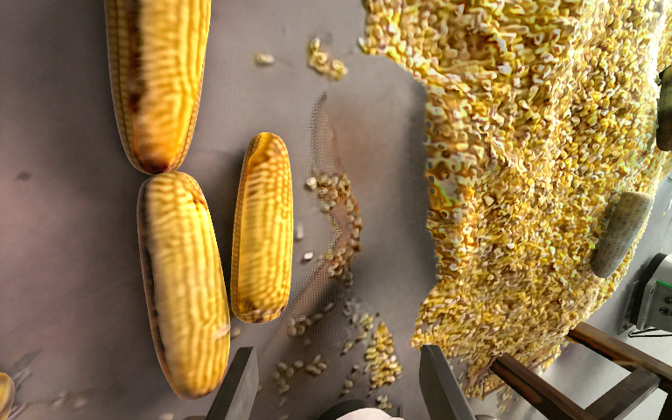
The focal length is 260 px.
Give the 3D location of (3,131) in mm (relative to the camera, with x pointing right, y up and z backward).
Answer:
(-216, 51, -171)

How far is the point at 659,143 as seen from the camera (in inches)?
15.24

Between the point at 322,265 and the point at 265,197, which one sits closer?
the point at 265,197

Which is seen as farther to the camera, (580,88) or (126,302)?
(580,88)

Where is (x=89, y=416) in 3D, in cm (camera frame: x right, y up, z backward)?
(-22.0, -18.5, -23.5)

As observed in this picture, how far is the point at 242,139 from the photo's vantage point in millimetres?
232

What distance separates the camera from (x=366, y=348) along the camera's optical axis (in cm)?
35.7

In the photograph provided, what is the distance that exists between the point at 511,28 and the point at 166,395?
0.512m

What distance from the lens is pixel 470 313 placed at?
40.9cm

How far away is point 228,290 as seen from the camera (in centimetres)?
25.9

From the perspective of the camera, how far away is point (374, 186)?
30.1 cm

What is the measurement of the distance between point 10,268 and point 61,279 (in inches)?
1.12

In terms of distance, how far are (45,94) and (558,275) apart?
0.608 m

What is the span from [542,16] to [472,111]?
11.2 cm

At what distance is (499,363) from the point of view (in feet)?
1.513

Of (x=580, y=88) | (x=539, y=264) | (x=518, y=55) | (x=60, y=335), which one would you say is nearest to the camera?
(x=60, y=335)

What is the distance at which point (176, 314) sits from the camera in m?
0.192

